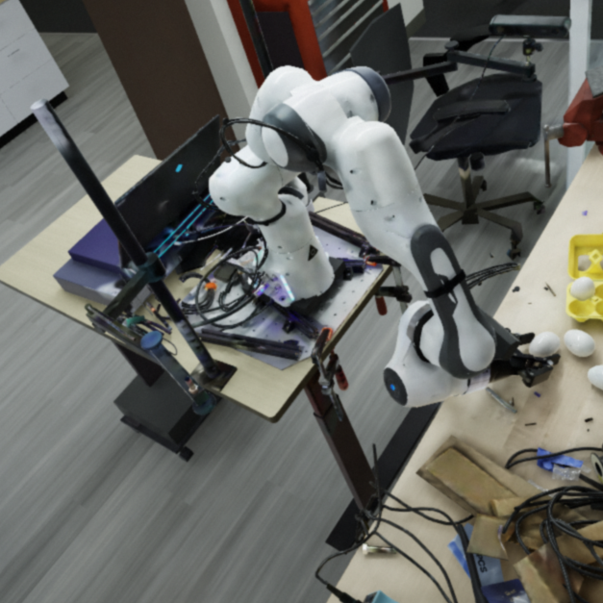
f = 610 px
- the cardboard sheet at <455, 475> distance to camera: 1.04 m
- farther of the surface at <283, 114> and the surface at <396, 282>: the surface at <396, 282>
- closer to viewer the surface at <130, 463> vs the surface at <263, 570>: the surface at <263, 570>
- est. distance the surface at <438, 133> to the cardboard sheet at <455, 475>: 1.65 m
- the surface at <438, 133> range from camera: 2.37 m
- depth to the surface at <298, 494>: 2.18 m
